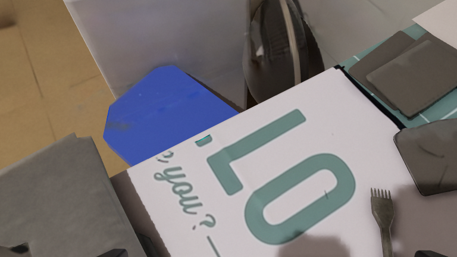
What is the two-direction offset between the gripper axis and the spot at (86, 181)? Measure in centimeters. Go 12.8 cm left and 2.2 cm down.
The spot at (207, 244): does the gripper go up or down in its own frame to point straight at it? It's down in the gripper's frame.
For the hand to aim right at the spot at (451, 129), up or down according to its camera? The answer is up.
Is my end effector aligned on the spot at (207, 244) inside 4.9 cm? Nope.
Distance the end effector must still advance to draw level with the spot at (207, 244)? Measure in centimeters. That'd be 15.0 cm.
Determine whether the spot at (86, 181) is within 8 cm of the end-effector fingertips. Nope.
